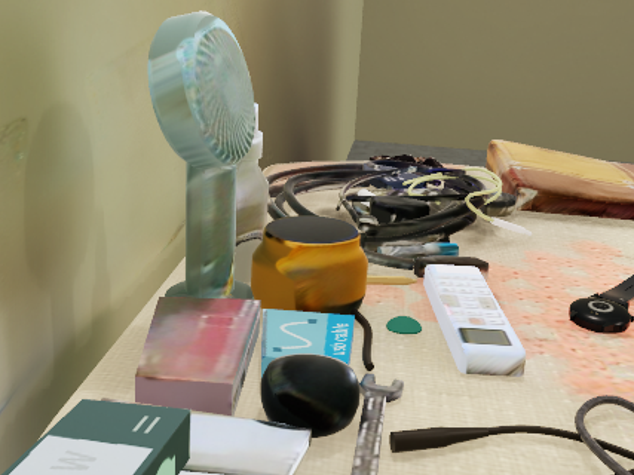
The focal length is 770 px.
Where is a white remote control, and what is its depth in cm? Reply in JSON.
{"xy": [462, 313], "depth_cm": 53.2}
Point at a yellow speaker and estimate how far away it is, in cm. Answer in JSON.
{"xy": [302, 281], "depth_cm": 52.2}
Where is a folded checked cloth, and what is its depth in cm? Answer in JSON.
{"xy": [599, 198], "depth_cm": 83.0}
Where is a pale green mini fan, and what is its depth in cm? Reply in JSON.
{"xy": [211, 88], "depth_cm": 48.5}
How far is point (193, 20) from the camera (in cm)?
48.7
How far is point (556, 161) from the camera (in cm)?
96.3
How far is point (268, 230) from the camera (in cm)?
54.5
